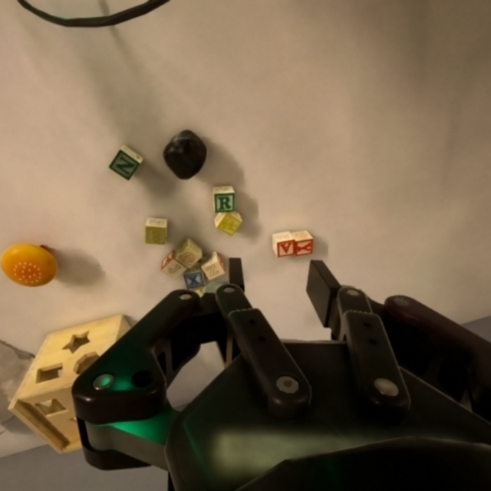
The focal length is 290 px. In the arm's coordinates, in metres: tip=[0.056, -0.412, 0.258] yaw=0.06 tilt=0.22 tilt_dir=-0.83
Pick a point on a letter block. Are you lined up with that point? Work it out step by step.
Letter block: pixel (168, 265)
Where the gripper would land: (221, 158)
Offset right in the picture: about -0.084 m
Offset up in the picture: about -0.160 m
Picture right, in the arm's axes = (cos(yaw), sin(yaw)) = (cos(0.06), sin(0.06)) = (0.998, 0.060)
Picture up, in the arm's axes = (-sin(yaw), cos(yaw)) = (-0.060, 0.998)
Move = offset right * picture right + offset up * picture up = -0.084 * (0.998, 0.060) + (-0.160) * (-0.060, 0.998) = (-0.074, -0.165) m
Goal = tip + move = (0.056, -0.412) + (-0.074, -0.165) = (-0.018, -0.577) m
Length of the move = sqrt((-0.074)^2 + (-0.165)^2) = 0.181 m
Lined up (within 0.02 m)? 0.181 >= 0.02, so no
